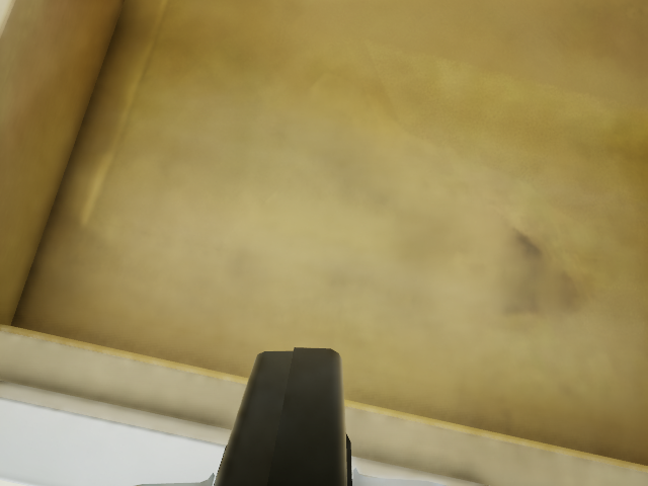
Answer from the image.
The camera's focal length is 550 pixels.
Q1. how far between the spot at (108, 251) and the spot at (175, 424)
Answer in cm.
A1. 13.0 centimetres

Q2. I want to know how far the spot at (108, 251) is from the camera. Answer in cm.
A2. 26.5 centimetres

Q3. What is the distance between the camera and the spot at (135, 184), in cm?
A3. 27.3 centimetres

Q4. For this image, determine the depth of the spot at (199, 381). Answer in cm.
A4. 17.6 centimetres

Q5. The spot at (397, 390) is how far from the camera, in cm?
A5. 26.3 centimetres

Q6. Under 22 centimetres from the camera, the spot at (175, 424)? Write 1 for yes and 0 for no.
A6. 1

